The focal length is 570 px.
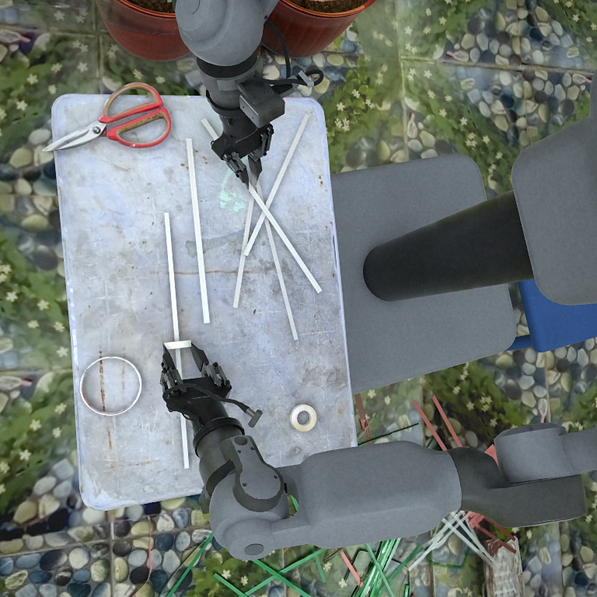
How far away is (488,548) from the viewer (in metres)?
1.551

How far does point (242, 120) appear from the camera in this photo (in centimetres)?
76.0

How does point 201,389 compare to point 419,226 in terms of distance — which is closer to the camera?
point 201,389

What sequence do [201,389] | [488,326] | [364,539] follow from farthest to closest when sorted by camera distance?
[488,326] > [201,389] > [364,539]

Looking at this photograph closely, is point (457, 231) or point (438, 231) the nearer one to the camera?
point (457, 231)

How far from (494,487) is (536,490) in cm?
4.6

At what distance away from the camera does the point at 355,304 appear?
122.2 cm

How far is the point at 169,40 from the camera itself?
4.189 ft

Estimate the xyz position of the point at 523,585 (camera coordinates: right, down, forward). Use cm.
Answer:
(62.0, 79.2, 156.6)

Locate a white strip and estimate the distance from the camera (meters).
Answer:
(270, 217), 0.937 meters

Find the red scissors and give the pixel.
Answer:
(92, 130)

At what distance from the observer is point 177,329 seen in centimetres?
88.3

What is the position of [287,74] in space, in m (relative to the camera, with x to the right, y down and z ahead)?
(-0.015, -0.295, 0.746)

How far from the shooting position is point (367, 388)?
122.0 cm

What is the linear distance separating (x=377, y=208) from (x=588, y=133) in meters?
0.703

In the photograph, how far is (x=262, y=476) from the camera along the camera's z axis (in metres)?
0.646

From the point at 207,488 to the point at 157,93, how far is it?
0.603 metres

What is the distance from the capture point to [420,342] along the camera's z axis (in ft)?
4.117

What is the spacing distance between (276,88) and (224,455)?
45.0 centimetres
